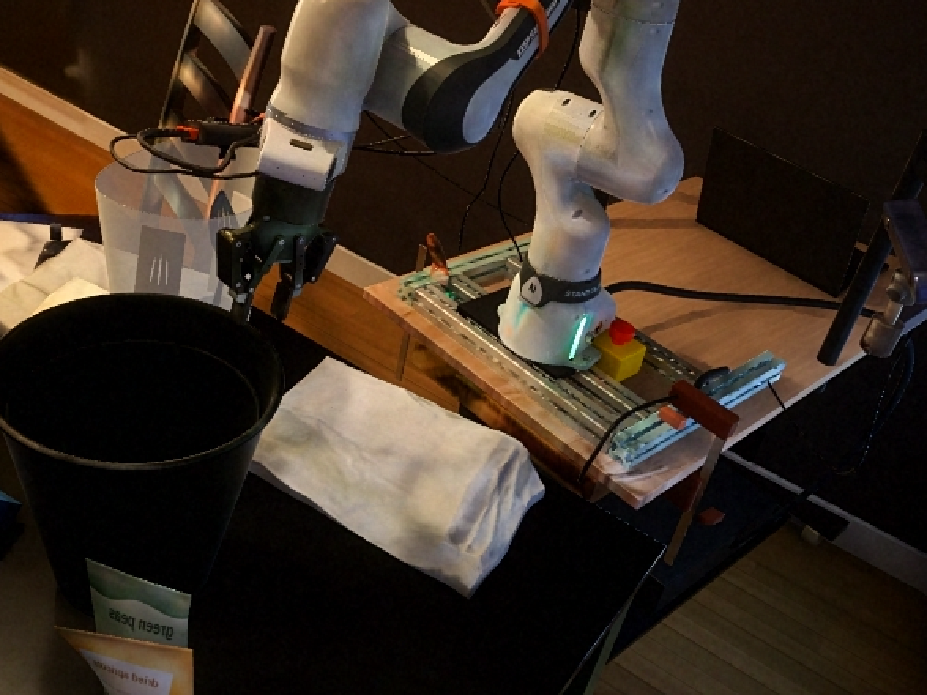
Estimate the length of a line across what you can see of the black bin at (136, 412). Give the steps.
Actual size ≈ 31.8 cm
Opposite edges: (96, 294), (210, 571)
Size in pixels = √((210 - 96)² + (571 - 294)²) = 300 px
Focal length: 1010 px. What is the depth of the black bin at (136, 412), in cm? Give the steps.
Depth = focal length × actual size / size in pixels = 1010 × 31.8 / 300 = 107.1 cm
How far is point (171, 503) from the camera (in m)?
0.929
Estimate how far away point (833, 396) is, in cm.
238.0
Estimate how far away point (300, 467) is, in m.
1.258
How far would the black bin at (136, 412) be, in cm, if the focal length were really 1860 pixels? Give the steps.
Depth = focal length × actual size / size in pixels = 1860 × 31.8 / 300 = 197.2 cm
